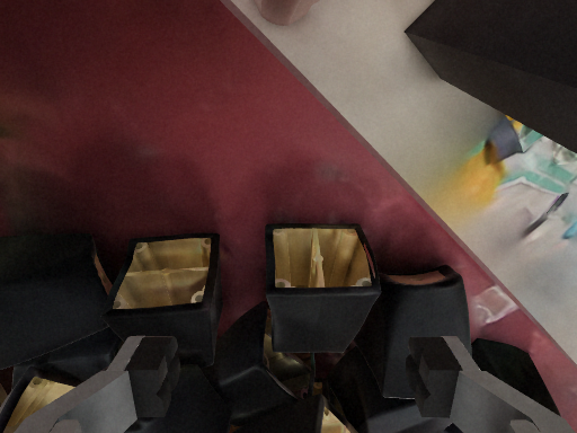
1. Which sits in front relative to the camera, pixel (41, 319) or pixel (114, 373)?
Pixel (114, 373)
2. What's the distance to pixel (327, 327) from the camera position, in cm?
20.3 cm
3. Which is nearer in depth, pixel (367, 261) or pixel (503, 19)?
Pixel (367, 261)
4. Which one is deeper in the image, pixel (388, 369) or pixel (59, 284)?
Pixel (388, 369)
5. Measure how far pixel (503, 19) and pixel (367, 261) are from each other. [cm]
47.9 cm
